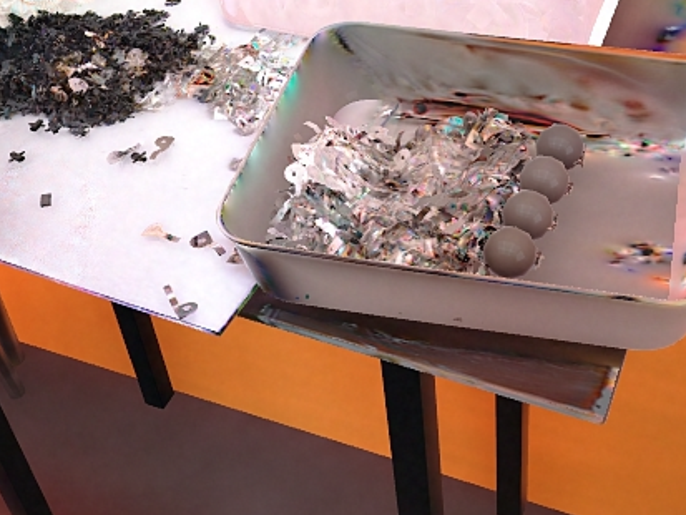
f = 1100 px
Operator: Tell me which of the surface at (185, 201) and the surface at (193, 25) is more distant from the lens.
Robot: the surface at (193, 25)
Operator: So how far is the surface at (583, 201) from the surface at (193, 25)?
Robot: ~31.7 centimeters
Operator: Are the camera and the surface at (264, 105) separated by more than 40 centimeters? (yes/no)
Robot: yes
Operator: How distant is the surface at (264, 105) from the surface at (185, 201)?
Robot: ~9.3 centimeters
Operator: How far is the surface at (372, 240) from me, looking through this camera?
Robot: ~55.4 centimeters
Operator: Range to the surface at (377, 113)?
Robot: ~66.5 centimeters
